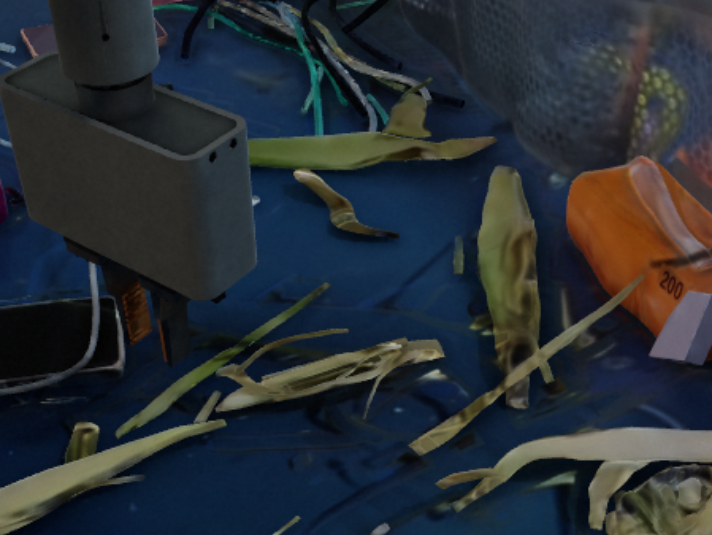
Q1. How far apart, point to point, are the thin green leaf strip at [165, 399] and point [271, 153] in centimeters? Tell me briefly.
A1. About 29.6 cm.

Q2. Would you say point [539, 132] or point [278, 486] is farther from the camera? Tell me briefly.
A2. Point [539, 132] lies farther out.

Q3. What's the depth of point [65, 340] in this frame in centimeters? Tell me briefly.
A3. I'd say 69.5 cm.

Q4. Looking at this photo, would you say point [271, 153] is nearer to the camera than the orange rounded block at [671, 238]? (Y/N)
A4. N.

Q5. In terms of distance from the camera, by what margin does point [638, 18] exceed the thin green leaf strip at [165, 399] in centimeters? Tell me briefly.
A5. Point [638, 18] is 15.6 cm farther back.

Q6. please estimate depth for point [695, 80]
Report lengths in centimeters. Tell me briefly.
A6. Looks like 80.4 cm.

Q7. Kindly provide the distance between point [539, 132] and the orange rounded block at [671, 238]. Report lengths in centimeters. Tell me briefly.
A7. Close to 22.6 cm.

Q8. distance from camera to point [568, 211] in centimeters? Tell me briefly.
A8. Approximately 80.7 cm.

